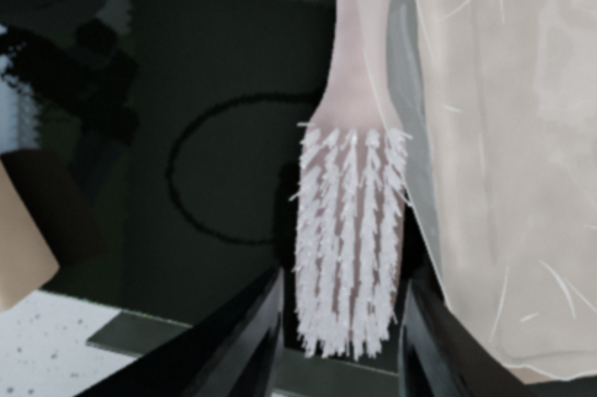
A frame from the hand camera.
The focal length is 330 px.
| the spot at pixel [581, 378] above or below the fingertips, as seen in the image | Below. |
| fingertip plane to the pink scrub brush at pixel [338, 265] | 12 millimeters. |
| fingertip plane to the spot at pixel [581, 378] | 11 millimeters. |
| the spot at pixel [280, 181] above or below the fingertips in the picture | Above. |
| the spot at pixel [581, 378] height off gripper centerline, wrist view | Down by 45 millimeters. |
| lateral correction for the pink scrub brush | Left by 2 millimeters. |
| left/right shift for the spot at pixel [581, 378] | Right by 85 millimeters. |
